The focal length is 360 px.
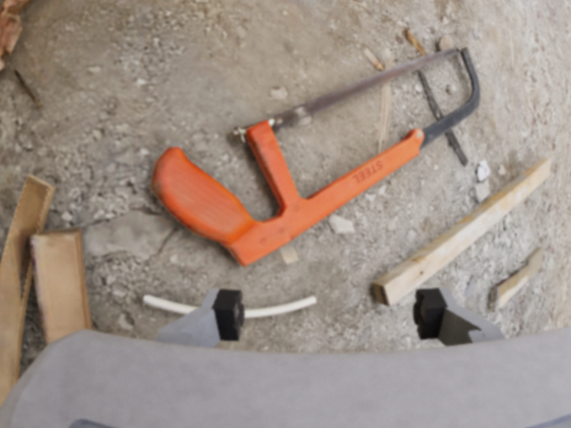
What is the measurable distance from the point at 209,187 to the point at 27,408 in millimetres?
210

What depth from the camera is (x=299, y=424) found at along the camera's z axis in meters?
0.082

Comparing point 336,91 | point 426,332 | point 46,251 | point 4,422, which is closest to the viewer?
point 4,422

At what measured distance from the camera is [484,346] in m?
0.100

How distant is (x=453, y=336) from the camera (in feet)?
0.430

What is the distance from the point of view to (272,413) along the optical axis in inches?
3.37

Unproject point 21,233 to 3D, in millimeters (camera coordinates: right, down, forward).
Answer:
(-187, 18, 208)

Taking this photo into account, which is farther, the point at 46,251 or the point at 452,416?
the point at 46,251

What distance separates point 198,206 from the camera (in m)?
0.266

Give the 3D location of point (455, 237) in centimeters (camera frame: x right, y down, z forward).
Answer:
(20.8, 3.2, 40.5)

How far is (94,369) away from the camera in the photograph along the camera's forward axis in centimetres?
9.7

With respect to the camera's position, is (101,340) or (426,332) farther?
(426,332)

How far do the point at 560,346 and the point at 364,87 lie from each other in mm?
308

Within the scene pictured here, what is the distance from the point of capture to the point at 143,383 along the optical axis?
0.308 feet

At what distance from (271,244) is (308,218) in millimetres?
41

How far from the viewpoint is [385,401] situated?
3.40 inches

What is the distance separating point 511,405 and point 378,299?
304 millimetres
